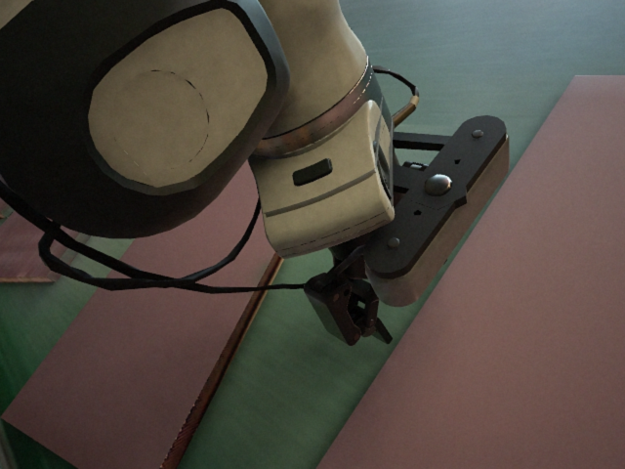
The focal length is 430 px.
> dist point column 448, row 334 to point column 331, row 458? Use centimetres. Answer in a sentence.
I get 13cm.
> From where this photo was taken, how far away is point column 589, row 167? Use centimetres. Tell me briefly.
Somewhere near 37cm.
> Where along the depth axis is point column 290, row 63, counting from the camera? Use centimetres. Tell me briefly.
Around 19cm.
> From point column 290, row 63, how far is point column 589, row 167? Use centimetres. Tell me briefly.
About 32cm.
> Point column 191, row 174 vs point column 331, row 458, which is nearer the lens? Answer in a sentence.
Point column 191, row 174 is nearer the lens.
